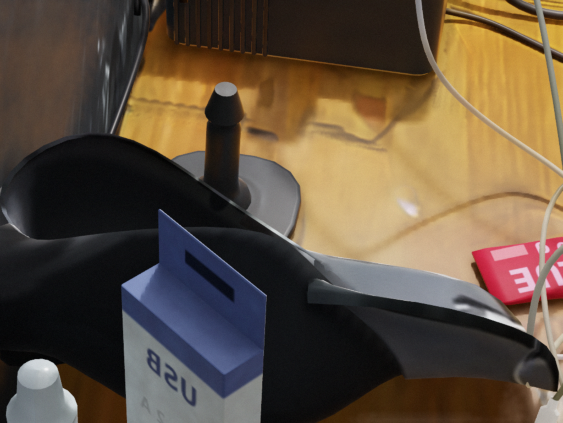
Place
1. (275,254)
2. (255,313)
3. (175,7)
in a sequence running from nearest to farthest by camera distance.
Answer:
1. (255,313)
2. (275,254)
3. (175,7)

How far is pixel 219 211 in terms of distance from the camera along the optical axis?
0.776 metres

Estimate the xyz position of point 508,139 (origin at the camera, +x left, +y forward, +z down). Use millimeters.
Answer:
(-130, 857, -42)

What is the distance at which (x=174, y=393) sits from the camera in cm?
57.6

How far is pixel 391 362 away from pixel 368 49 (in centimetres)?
30.5

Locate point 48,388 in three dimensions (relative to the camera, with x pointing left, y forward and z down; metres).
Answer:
(0.087, 0.553, 0.065)

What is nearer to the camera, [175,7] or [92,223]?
[92,223]

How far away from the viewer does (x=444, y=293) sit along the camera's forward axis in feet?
2.526

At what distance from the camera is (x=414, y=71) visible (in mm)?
940

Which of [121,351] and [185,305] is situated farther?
[121,351]

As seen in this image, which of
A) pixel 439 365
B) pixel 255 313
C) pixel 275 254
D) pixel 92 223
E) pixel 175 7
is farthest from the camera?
pixel 175 7

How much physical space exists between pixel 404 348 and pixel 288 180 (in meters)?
0.208

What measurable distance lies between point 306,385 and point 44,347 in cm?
11.5

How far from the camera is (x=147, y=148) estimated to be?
76.8 centimetres

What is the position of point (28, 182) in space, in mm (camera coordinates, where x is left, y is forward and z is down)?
(124, 730, -14)

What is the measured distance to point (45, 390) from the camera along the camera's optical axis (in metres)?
0.553

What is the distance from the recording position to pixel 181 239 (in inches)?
21.97

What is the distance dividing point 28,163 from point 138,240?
125 mm

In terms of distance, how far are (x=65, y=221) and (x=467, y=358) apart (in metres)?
0.226

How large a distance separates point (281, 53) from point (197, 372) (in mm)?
428

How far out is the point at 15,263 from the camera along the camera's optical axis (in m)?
0.627

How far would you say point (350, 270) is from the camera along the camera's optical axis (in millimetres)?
769

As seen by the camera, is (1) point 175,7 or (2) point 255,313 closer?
(2) point 255,313
